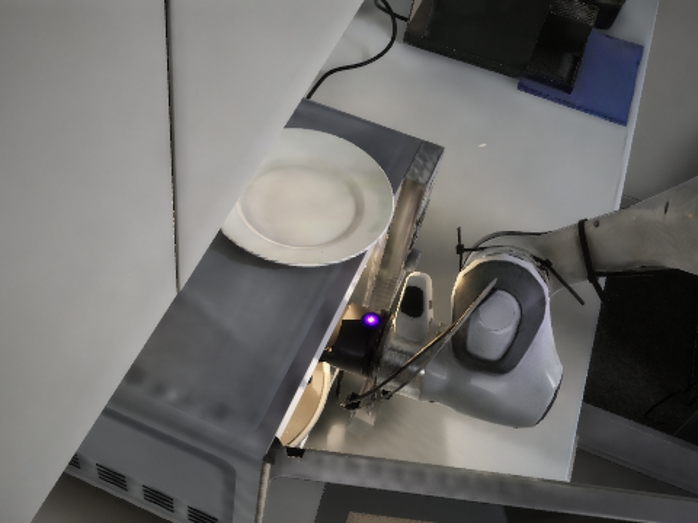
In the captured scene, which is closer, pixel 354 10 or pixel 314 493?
pixel 354 10

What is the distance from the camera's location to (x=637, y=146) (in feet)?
7.578

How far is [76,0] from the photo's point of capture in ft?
0.447

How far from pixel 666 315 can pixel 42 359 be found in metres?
2.353

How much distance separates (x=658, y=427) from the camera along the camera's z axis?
2.071m

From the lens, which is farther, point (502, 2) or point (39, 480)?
point (502, 2)

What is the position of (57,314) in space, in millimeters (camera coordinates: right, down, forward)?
(-64, 12, 173)

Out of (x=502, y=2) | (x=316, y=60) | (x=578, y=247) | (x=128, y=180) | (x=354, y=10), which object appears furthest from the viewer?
(x=502, y=2)

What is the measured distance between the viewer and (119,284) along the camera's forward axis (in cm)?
20.2

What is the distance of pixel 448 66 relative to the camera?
141.6 centimetres

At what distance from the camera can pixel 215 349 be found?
0.687 metres

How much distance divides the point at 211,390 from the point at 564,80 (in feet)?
3.256

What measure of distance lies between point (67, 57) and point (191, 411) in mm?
539

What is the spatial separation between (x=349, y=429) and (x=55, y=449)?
71.1 centimetres

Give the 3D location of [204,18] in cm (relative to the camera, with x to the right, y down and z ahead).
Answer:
(-3.5, -5.9, 19.3)

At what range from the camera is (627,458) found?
3.901ft

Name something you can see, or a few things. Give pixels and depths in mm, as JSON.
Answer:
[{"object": "flat blue slab", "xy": [596, 82], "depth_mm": 1435}]

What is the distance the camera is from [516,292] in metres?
0.763
